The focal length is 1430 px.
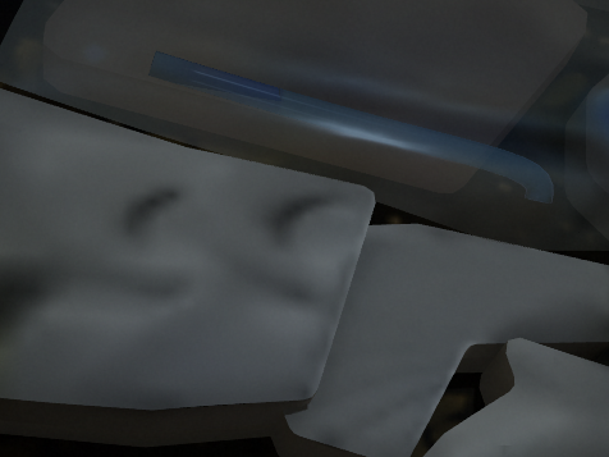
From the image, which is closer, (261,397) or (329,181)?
(261,397)

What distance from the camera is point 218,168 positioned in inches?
11.80

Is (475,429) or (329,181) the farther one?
(329,181)

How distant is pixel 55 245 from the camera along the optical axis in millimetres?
281

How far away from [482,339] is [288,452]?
47mm

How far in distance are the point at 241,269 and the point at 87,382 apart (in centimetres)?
3.8

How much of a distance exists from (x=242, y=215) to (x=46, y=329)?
0.152ft

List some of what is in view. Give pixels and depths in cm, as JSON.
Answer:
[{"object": "white plaster starfish", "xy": [591, 453], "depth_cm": 28.1}, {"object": "white slab", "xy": [129, 300], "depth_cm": 28.0}]

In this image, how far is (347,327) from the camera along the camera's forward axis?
11.49 inches

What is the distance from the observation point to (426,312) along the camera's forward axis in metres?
0.297

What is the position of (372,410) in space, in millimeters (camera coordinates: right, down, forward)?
(14, 36, 286)

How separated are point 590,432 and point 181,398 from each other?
0.081 metres

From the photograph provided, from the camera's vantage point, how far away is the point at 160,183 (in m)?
0.294

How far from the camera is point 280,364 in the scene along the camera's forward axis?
0.923 feet

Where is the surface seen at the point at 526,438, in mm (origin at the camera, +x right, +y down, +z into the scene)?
(44, 41, 281)

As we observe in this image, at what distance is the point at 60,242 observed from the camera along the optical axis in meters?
0.282

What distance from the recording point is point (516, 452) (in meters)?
0.280

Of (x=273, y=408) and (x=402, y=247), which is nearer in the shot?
(x=273, y=408)
